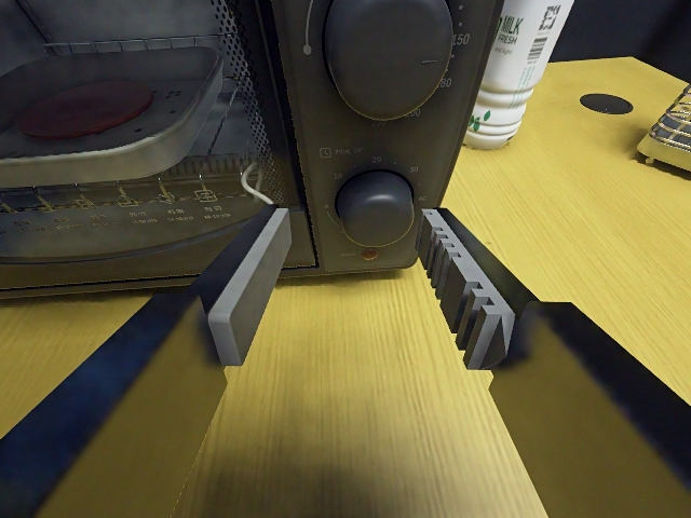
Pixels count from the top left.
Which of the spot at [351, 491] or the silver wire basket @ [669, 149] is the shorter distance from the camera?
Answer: The spot at [351, 491]
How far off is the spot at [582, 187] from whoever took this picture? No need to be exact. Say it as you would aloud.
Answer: Twenty-six centimetres
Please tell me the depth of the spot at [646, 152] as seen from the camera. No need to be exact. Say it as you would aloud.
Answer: Twenty-seven centimetres
